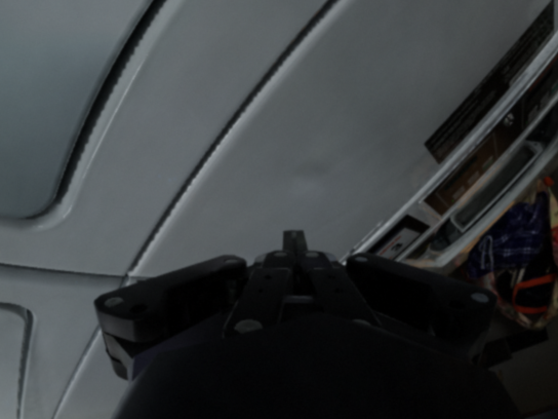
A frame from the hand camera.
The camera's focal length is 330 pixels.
Input: How much distance separates the camera from the blue plaid cloth near (507, 241)?
Output: About 35 inches.
Input: How much distance separates the camera from the point at (506, 327)?
Output: About 42 inches.
Input: How much distance separates the camera from the point at (44, 60)?
Output: About 4 inches.
Input: How much distance separates the camera from the point at (512, 329)?
Output: About 42 inches.
Input: How much distance separates the camera from the point at (100, 314)?
Output: About 3 inches.
Input: How much distance separates the camera from the point at (40, 68)?
Output: About 4 inches.
Input: Depth reading at the point at (276, 394)?
Output: About 1 inch.
